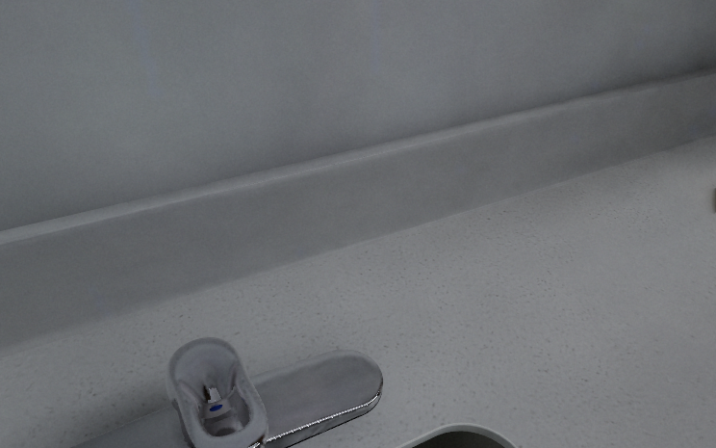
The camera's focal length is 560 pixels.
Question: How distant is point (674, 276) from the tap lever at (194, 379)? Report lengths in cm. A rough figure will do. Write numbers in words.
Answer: forty-six centimetres

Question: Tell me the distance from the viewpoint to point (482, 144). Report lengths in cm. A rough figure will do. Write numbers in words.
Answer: fifty-five centimetres

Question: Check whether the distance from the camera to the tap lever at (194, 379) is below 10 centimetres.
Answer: no

